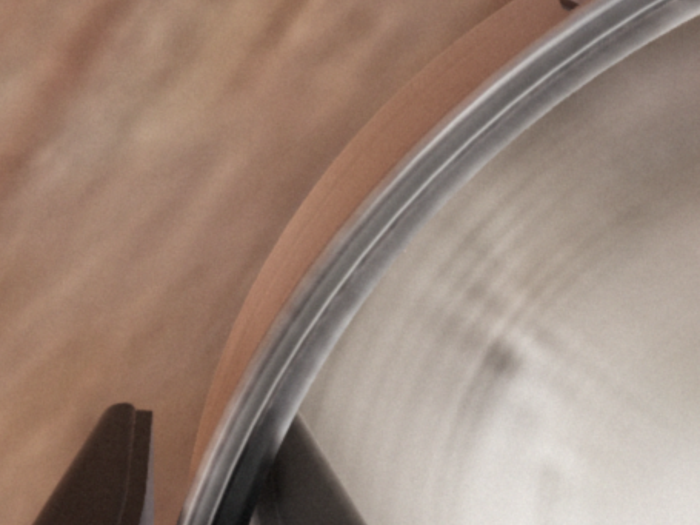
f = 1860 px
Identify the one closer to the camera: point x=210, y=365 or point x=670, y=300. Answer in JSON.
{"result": "point x=670, y=300"}
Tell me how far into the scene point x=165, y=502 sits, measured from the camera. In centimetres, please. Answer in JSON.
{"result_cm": 15.7}
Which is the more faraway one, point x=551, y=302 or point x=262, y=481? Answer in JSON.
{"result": "point x=551, y=302"}
